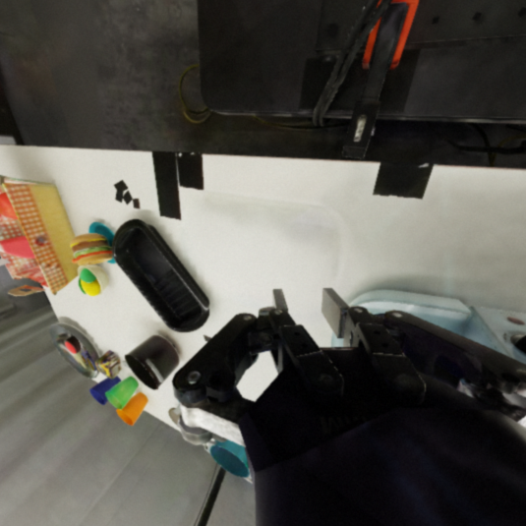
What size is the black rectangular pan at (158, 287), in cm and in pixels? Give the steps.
Physical size ≈ 25.3 cm
Opposite edges: (120, 225), (198, 328)
Size in pixels = √((198 - 120)² + (328 - 225)²) = 129 px
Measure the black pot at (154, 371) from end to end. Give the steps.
Physical size ≈ 10.7 cm
Opposite edges: (138, 345), (170, 375)
Size in pixels = √((170 - 138)² + (375 - 345)²) = 44 px
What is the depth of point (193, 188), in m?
0.358
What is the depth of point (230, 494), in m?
0.869
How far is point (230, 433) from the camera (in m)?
0.074
